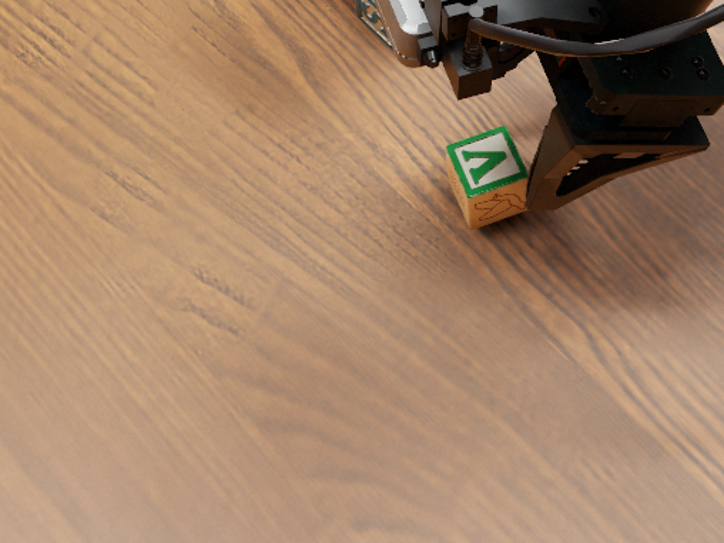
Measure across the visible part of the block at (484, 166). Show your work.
Actual span ≈ 4.0 cm
Edges: (473, 135), (503, 218)
Span in pixels = sqrt((503 - 473)^2 + (218 - 135)^2) = 88 px
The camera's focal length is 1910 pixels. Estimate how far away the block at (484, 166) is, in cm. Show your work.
Depth = focal length * actual span / span in pixels = 1910 * 4.0 / 88 = 86.8 cm
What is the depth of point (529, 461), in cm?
80.3
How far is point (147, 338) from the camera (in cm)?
84.5
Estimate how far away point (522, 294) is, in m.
0.842
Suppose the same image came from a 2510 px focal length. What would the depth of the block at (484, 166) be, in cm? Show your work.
Depth = focal length * actual span / span in pixels = 2510 * 4.0 / 88 = 114.1 cm
